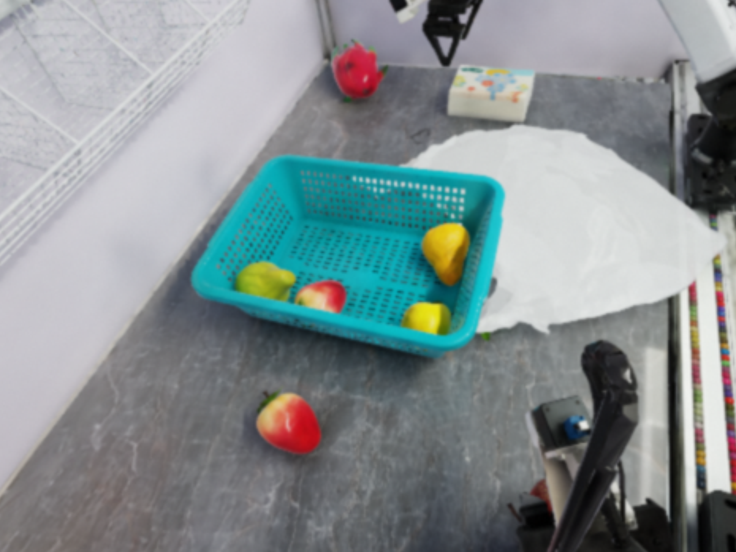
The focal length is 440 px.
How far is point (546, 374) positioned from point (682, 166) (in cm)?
44.7

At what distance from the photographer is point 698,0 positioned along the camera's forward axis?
55.4 centimetres

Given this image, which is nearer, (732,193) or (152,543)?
(152,543)

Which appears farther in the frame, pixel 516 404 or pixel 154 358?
pixel 154 358

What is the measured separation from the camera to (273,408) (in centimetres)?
48.3

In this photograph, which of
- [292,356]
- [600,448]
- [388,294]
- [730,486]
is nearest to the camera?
[600,448]

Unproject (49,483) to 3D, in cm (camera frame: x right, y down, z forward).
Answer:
(-38.4, 25.0, 52.6)

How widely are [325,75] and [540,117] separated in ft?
1.601

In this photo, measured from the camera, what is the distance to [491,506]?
0.450 metres

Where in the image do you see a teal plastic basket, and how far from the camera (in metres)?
[284, 184], 0.692 metres

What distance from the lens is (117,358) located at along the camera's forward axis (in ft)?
2.041

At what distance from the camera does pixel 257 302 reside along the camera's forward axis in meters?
0.512

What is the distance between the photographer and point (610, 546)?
0.918 ft

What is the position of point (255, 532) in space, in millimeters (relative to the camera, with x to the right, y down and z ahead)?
(-120, 273, 464)

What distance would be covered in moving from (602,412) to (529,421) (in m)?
0.157

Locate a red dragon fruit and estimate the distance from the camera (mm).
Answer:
[363,68], 875 mm

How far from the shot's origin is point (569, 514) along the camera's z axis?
0.615 ft

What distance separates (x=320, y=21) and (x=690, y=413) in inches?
40.92

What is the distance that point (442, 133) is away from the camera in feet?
2.731

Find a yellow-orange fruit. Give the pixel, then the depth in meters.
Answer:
(450, 247), 0.595 meters
